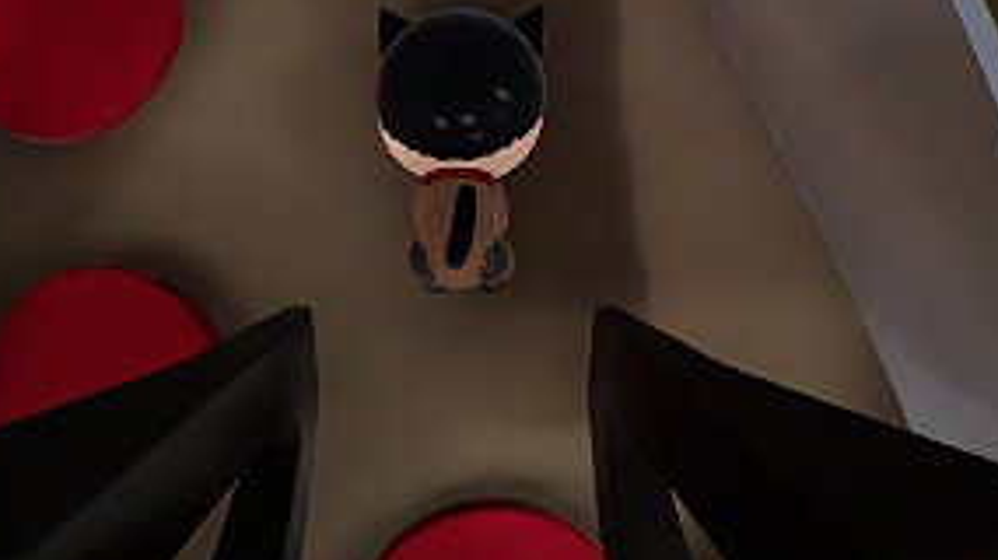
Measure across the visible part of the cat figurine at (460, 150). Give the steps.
Actual size ≈ 4.1 cm
Edge pixels: (460, 10), (460, 287)
Apparent size = 287 - 10 = 277 px
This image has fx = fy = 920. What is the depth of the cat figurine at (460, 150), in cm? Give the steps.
Distance from the camera = focal length * actual size / apparent size = 920 * 4.1 / 277 = 13.6 cm
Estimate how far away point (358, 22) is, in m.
0.153
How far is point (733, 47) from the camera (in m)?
0.151
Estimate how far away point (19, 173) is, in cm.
15.0
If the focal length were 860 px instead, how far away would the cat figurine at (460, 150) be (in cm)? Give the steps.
Distance from the camera = focal length * actual size / apparent size = 860 * 4.1 / 277 = 12.7 cm
